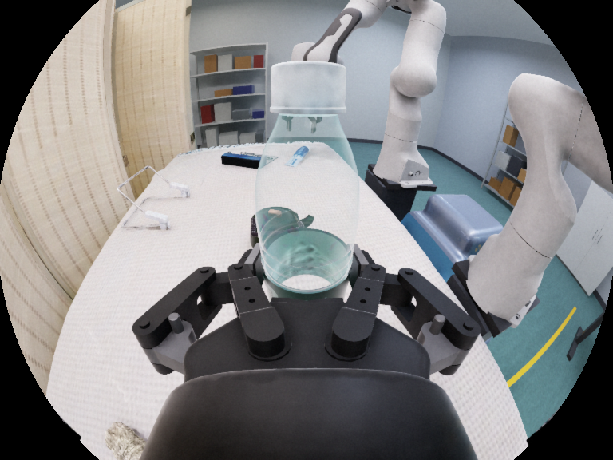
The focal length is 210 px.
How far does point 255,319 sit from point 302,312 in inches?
0.88

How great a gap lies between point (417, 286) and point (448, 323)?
0.028m

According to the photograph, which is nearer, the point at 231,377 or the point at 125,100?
the point at 231,377

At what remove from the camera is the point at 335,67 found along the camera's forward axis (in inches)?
2.56

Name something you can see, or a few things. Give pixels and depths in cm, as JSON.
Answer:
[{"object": "silver metal folding stand", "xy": [183, 188], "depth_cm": 50.6}]

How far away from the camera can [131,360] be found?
186 mm

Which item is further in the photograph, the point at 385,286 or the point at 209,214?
the point at 209,214

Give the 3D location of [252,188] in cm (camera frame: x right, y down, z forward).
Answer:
(-15.0, -11.7, 57.4)

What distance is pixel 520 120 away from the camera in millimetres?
166

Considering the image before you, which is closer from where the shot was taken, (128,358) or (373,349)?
(373,349)

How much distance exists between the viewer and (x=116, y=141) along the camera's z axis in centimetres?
47.2

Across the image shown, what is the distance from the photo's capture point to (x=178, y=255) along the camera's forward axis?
357 mm

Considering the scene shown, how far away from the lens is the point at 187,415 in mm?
19

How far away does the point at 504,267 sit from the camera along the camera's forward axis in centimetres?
23.1

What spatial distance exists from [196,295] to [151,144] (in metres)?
1.206

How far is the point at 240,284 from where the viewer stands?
0.280 ft

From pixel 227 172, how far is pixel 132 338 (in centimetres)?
56.7

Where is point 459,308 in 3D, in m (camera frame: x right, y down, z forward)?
(0.066, 0.034, 0.071)
